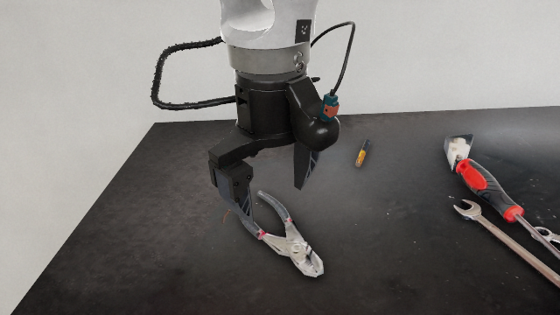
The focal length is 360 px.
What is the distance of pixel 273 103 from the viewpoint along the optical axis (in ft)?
1.055

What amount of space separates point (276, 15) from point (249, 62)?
0.046m

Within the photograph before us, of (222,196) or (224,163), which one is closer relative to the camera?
(224,163)

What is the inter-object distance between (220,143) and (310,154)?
122mm

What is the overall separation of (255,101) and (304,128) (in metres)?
0.051

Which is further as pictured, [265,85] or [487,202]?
[487,202]

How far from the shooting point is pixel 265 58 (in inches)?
11.55

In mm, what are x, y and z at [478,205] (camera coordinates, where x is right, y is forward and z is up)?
(256, 468, -62)

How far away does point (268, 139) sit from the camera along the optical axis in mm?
340

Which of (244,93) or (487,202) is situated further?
(487,202)

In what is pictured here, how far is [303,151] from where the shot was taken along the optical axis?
42.8 cm

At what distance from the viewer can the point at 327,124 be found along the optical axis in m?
0.306

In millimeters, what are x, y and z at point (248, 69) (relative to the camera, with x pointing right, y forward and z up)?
(-26, 303, 74)

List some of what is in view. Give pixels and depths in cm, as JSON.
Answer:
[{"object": "large silver wrench", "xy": [537, 265], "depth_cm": 38.2}, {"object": "slip joint pliers", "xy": [302, 251], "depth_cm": 41.3}]

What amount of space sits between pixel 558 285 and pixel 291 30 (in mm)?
359

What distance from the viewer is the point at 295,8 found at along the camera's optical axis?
0.885 ft

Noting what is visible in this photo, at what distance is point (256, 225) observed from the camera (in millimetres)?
455

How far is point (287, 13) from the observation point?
0.270 meters
